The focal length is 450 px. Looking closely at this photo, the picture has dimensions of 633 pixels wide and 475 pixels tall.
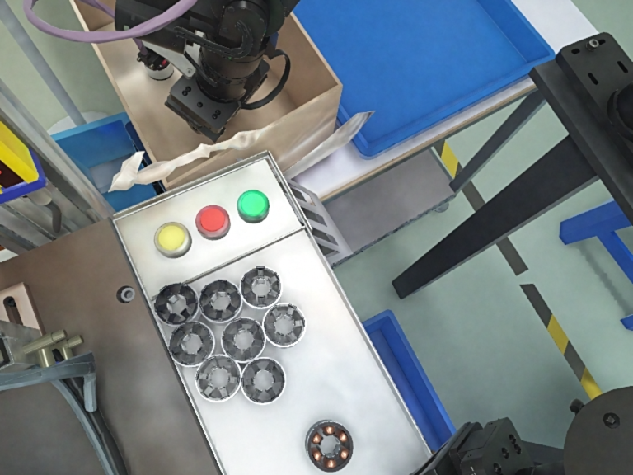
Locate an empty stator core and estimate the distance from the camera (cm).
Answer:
(189, 360), 35.1 cm

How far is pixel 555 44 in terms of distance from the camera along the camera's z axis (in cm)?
69.9

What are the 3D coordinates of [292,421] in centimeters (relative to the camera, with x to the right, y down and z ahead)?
(-2.0, 14.9, 36.5)

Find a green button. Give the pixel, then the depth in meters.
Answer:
(258, 204), 0.405 meters

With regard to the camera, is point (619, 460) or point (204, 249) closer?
point (619, 460)

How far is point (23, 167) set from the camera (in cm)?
24.7

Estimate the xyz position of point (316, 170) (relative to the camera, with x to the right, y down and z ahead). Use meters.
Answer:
(0.001, -0.088, 0.588)

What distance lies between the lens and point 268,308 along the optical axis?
373mm

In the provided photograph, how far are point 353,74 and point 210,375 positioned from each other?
45.9 cm

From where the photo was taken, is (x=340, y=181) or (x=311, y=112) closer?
(x=311, y=112)

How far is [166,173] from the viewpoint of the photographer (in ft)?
1.313

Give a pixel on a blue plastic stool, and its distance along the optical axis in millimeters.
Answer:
(599, 216), 1228 millimeters

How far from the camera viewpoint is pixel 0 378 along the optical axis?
0.216 meters

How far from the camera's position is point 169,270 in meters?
0.391

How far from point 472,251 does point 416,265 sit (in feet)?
0.847

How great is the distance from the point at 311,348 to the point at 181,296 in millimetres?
116

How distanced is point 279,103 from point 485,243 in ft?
1.353

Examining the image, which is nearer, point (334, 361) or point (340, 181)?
point (334, 361)

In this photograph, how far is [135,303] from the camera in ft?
1.202

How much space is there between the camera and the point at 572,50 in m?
0.469
